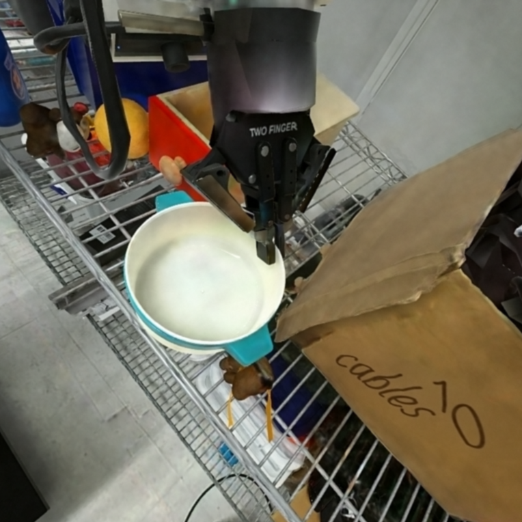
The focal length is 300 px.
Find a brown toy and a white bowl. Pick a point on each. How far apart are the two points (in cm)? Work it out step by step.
Brown toy: pixel (255, 375), depth: about 27.3 cm
White bowl: pixel (211, 283), depth: about 29.4 cm
Gap in the image plane: about 9.4 cm
Depth gap = 29.4 - 27.3 = 2.1 cm
Total distance = sqrt(gap in the image plane^2 + depth gap^2) = sqrt(9.4^2 + 2.1^2) = 9.6 cm
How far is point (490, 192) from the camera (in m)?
0.236
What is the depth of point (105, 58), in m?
0.096
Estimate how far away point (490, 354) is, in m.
0.179
